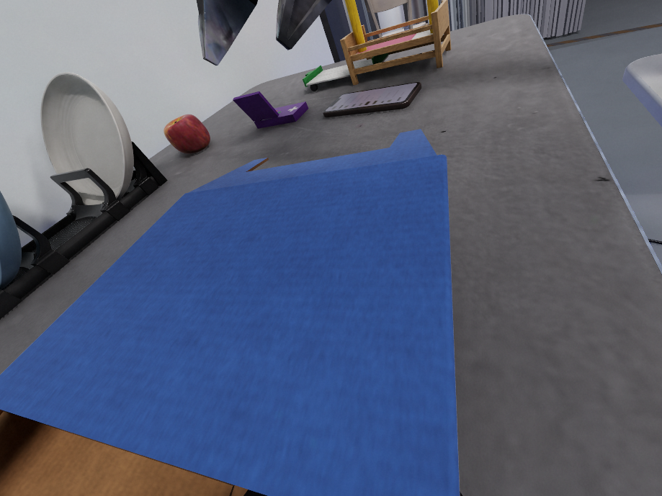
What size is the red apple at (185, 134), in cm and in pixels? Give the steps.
Physical size ≈ 6.8 cm
Endpoints: (173, 146), (201, 122)
Apparent size = sqrt((201 - 173)^2 + (146 - 122)^2) = 37 px
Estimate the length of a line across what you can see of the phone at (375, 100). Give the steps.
Physical size ≈ 15.8 cm
Endpoints: (325, 108), (417, 94)
Apparent size = sqrt((417 - 325)^2 + (108 - 94)^2) = 93 px
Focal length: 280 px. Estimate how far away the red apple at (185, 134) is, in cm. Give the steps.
Depth = focal length * physical size / apparent size = 280 * 6.8 / 37 = 51.5 cm
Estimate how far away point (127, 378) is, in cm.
11.5
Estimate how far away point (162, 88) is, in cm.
65.5
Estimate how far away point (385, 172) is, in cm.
17.3
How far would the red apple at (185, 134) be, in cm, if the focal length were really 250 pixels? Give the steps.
Depth = focal length * physical size / apparent size = 250 * 6.8 / 37 = 45.9 cm
